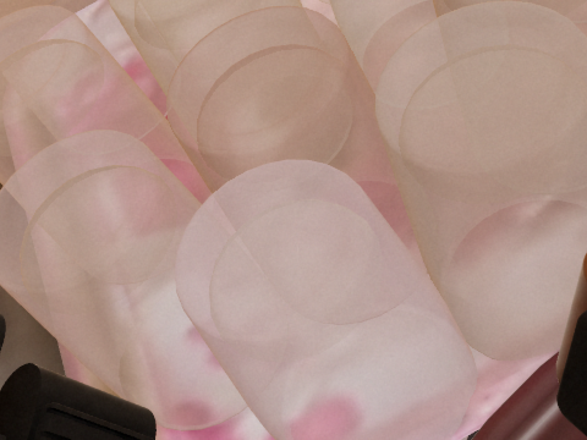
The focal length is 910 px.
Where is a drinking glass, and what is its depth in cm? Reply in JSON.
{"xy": [300, 342], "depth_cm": 19.4}
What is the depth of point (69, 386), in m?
0.143
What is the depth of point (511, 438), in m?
0.211
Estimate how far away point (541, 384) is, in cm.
21.4
